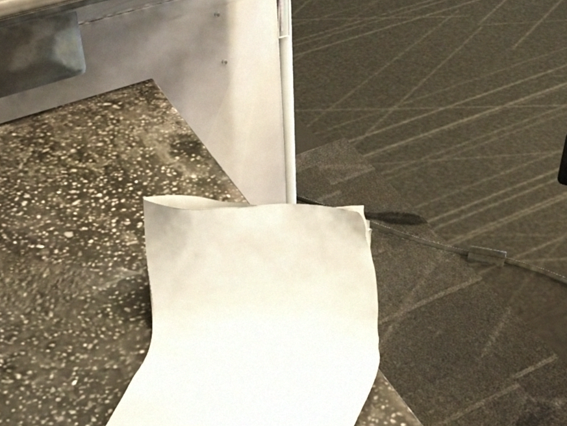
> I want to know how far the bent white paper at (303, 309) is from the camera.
Looks like 0.41 metres.
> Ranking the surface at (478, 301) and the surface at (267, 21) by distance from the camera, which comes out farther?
It's the surface at (478, 301).
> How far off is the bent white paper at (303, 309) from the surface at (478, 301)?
The distance is about 1.25 metres.
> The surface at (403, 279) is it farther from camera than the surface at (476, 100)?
No.
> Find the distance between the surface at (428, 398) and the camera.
Somewhere near 1.45 metres.
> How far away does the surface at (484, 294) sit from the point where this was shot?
Around 1.62 metres.
